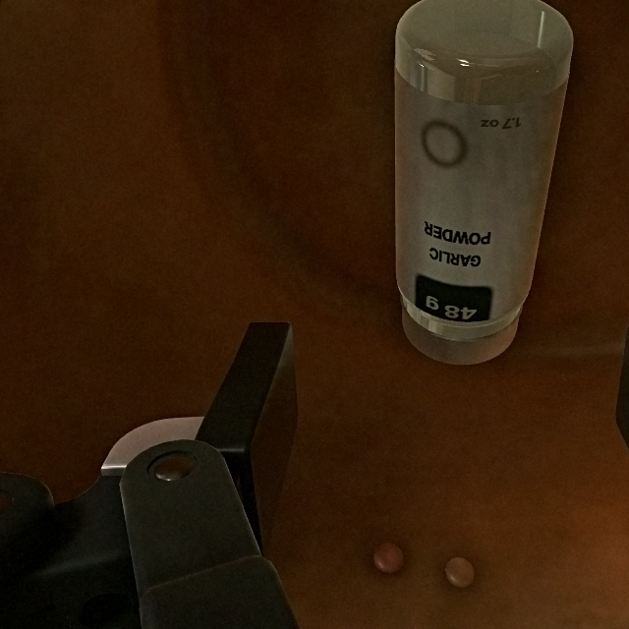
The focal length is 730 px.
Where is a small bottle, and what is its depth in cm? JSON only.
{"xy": [458, 126], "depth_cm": 17.1}
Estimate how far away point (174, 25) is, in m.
0.19
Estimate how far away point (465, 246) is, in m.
0.20
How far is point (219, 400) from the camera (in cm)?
10.1
